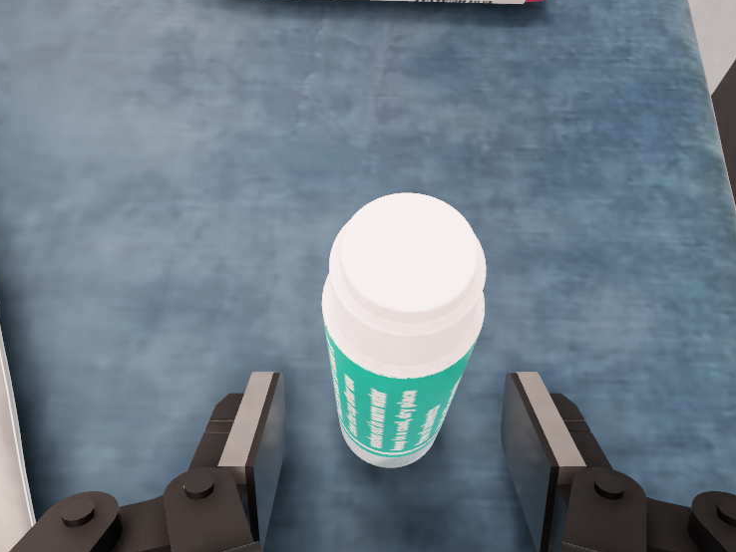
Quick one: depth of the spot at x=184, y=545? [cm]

9.6 cm

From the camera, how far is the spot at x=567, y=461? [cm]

11.5 cm

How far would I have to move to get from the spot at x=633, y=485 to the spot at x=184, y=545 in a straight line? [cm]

7.6 cm

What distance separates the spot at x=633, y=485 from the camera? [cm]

10.8 cm

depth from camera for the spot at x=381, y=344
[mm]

87 mm

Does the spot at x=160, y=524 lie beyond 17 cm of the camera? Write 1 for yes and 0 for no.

0

